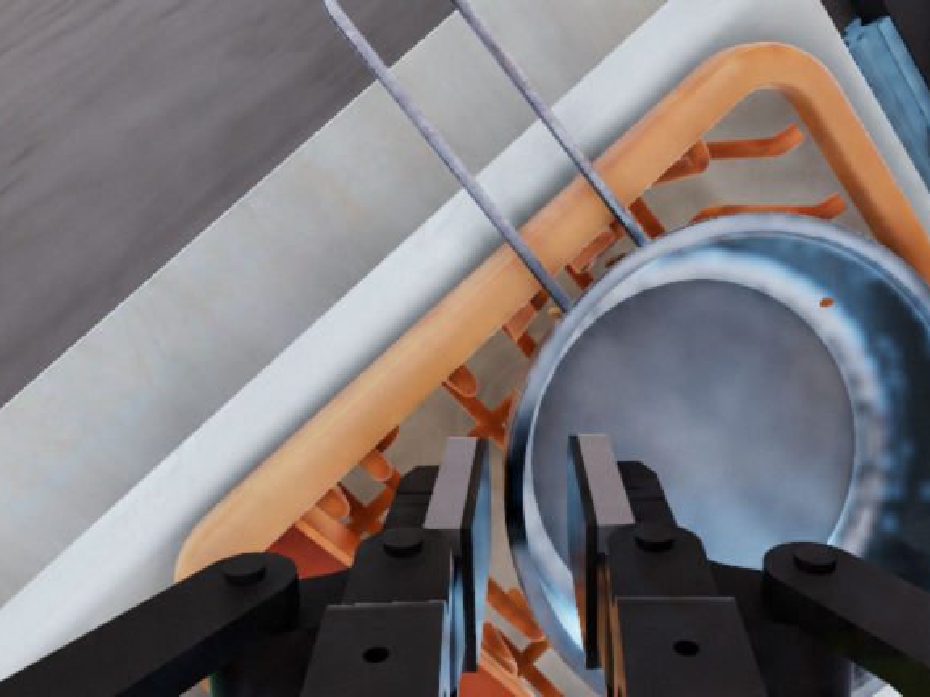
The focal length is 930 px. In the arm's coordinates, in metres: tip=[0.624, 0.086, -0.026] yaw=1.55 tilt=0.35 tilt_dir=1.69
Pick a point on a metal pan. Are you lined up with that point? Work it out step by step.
Metal pan: at (840, 428)
Going straight down, the gripper lands at: (516, 492)
Gap right in the image ~ 0.083 m
Gap up in the image ~ -0.005 m (measured in the arm's xy plane; from this camera angle, the point appears above the landing spot)
Image right, in the arm's axes = (cos(yaw), sin(yaw)) = (cos(1.55), sin(1.55)) = (0.021, 1.000)
Image up, in the arm's axes = (-sin(yaw), cos(yaw)) = (-1.000, 0.021)
Move = gap right * image right + gap up * image up = 0.083 * (0.021, 1.000) + (-0.005) * (-1.000, 0.021) = (0.007, 0.083) m
Target = tip + move = (0.624, 0.086) + (0.007, 0.083) = (0.631, 0.169) m
Length of the move = sqrt(0.007**2 + 0.083**2) = 0.083 m
Lined up (within 0.02 m)? 0.083 >= 0.02, so no
